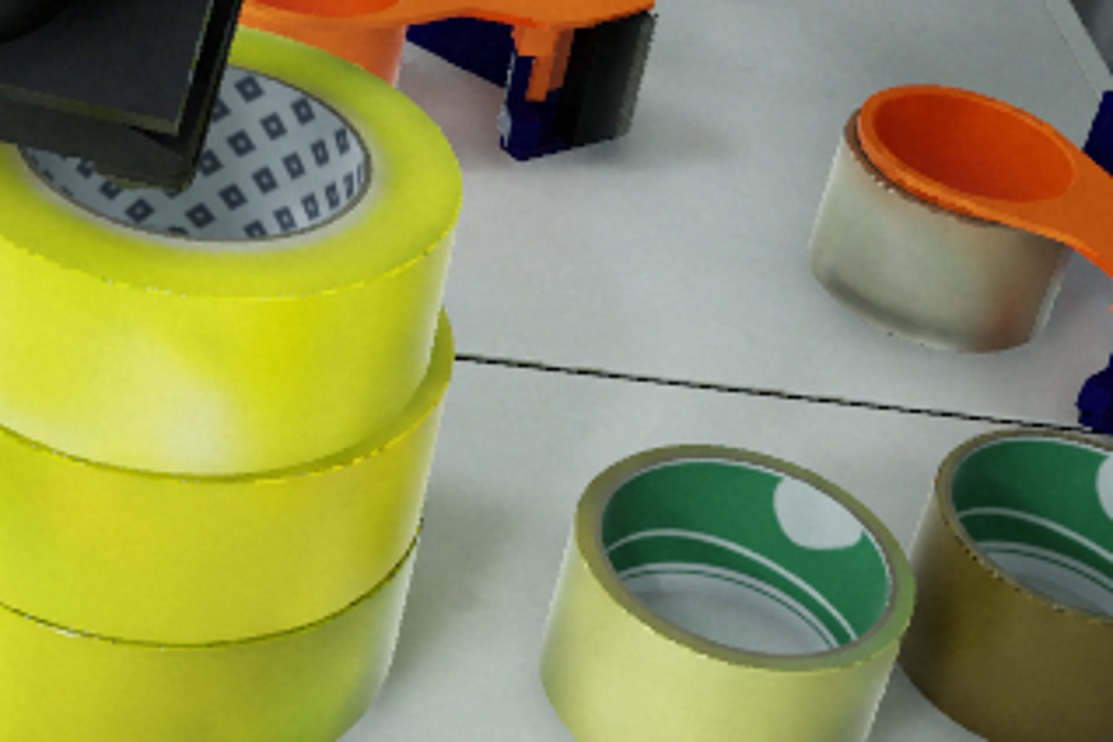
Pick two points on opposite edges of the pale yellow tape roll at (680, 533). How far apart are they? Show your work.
Actual size ≈ 8.7 cm
Edges: (560, 572), (888, 681)
Size in pixels = √((888 − 560)² + (681 − 572)²) = 346 px
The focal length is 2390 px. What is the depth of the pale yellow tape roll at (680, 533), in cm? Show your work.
Distance = focal length × actual size / size in pixels = 2390 × 8.7 / 346 = 60.1 cm
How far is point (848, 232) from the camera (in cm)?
80.7
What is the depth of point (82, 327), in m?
0.497
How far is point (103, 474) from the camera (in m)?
0.514
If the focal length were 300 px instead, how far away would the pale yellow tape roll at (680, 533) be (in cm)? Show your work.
Distance = focal length × actual size / size in pixels = 300 × 8.7 / 346 = 7.5 cm
